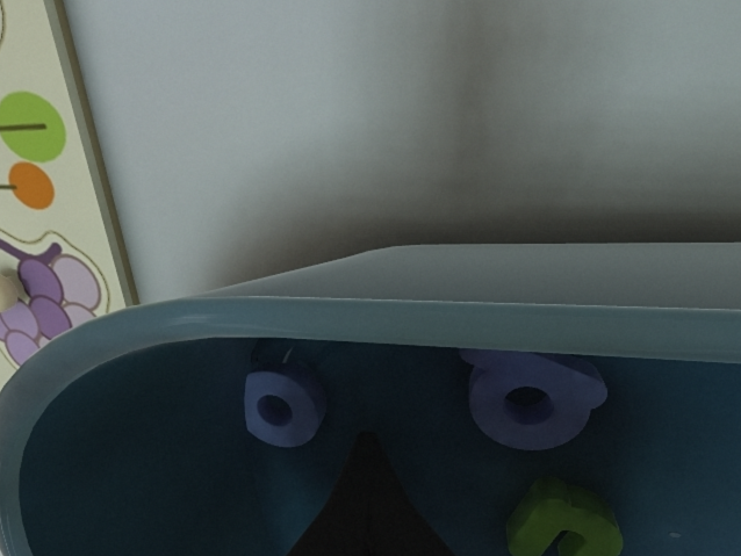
Q1. Relative to the gripper, how far over to the left or right is the wooden puzzle board @ [28, 151] (inches)? Positive means right.
A1. -3.4

Q2. how should u move the fingers to reach the spot at pixel [164, 58] (side, height, depth)
Give it in inches. Use signs: + is right and down and forward.
A2. (-1.8, -3.7, 0.8)

Q3. In this wrist-cam shot, should you move up or down to point straight at the wooden puzzle board @ [28, 151]?
A3. up

Q4. What vertical offset, in the gripper frame, lies between the spot at pixel [367, 123] and the gripper's approach axis (inches)? Positive means down.
A4. -3.2

Q5. Along the approach vector, what's the offset from the TCP to the wooden puzzle board @ [28, 151] (inches)?
A5. 1.0

Q6. What's the depth to the spot at pixel [367, 123] (inches)?
A6. 3.3

